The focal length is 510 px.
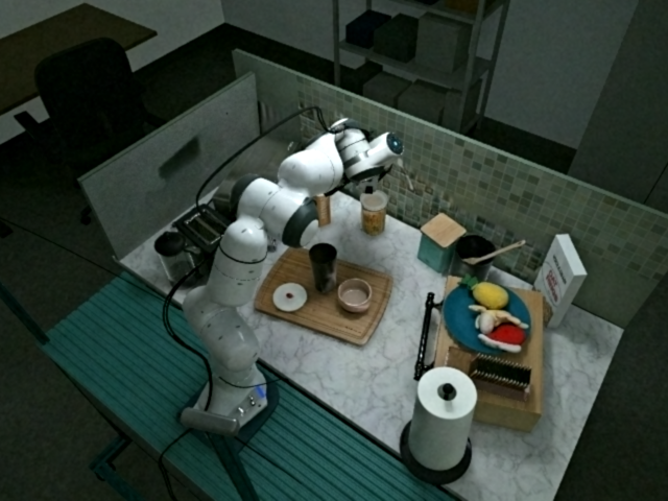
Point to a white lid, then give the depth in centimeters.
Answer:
(284, 300), 170.9 centimeters

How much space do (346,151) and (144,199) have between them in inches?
32.16

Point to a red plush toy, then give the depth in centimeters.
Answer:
[502,341], 142.4 centimeters

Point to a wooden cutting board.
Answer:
(321, 315)

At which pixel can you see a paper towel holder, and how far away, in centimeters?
(449, 478), 133.7 centimeters

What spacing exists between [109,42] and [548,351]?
2.382 m

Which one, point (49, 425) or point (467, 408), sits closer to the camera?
point (467, 408)

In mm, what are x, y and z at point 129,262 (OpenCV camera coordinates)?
(-741, 43, 1876)

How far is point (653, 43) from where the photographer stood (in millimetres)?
2358

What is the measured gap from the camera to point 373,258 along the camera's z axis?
1858mm

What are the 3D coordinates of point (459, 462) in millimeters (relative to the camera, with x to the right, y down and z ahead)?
(337, 568, 1360)

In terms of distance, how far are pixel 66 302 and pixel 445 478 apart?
2328mm

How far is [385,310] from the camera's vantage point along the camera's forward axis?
5.602 feet

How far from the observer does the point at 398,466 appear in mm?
1384

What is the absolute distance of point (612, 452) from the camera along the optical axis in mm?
2216

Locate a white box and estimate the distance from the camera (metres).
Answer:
(557, 267), 1.534 metres

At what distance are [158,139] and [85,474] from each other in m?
1.507

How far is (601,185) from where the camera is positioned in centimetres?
297.1

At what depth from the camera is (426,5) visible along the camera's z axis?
2997 mm

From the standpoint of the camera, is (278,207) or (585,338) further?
(585,338)

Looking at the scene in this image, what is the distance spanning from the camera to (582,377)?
1.529 meters

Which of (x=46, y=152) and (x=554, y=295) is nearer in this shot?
(x=554, y=295)

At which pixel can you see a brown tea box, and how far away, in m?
[517, 394], 1.321 m
